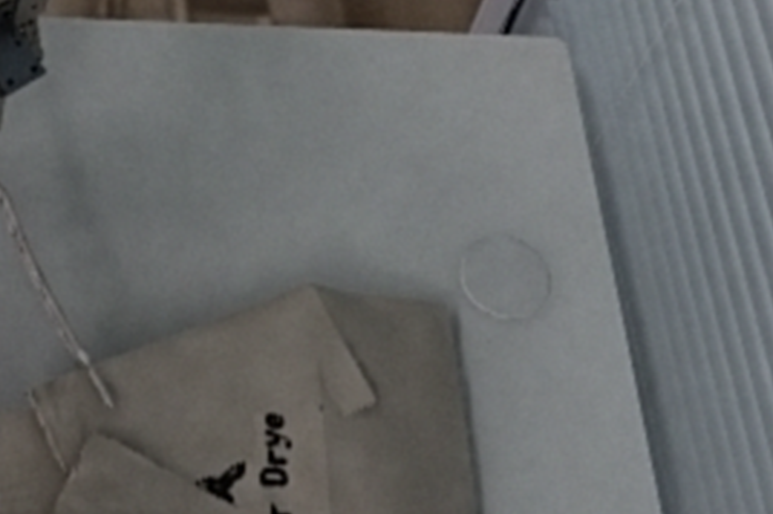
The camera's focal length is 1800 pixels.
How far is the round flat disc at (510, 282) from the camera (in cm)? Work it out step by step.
Physical size ≈ 6.2 cm
Edge pixels: (473, 245), (539, 311)
Size in pixels = √((539 − 473)² + (311 − 245)²) = 93 px
Depth = focal length × physical size ÷ size in pixels = 1800 × 6.2 ÷ 93 = 120.0 cm
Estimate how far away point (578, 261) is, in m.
1.20
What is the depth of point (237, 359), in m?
1.06
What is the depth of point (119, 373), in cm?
102.7
